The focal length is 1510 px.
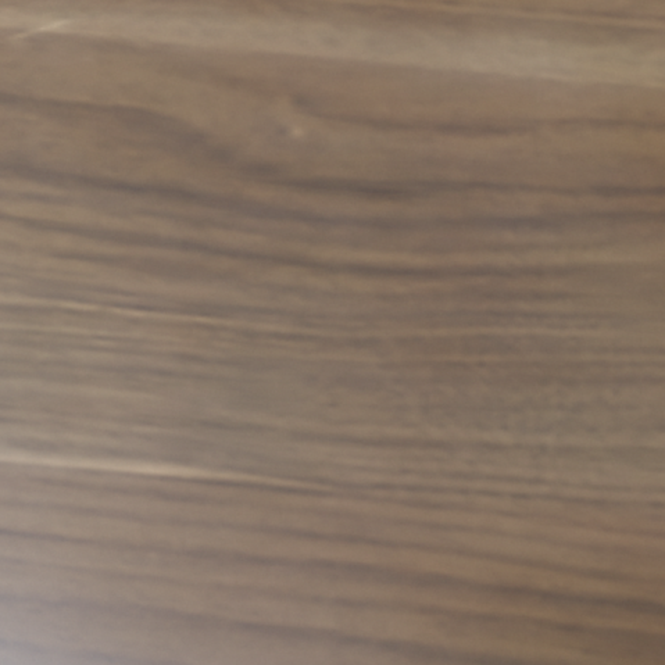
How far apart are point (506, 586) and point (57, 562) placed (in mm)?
98

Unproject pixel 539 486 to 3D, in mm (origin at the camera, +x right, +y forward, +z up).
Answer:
(46, 334, -34)

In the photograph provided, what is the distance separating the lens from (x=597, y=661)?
0.32 meters

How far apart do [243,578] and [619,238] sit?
0.12 m

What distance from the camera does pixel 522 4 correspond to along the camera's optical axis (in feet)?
1.23

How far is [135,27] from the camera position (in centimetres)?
37.0

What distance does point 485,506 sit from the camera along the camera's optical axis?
33.2cm

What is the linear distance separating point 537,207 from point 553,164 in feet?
0.04

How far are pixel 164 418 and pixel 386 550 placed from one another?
58 mm

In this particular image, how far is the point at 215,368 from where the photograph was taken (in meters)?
0.34

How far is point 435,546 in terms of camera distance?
32.8 cm

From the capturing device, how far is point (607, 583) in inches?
12.86

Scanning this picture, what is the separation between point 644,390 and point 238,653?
0.11m

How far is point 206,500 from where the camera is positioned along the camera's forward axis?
33.0 cm

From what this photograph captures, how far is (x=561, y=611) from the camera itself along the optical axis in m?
0.32

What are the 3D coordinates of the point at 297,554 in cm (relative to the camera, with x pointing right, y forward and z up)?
(-0.8, 32.7, -4.8)

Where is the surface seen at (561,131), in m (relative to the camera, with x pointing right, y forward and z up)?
(0.054, 0.364, 0.048)
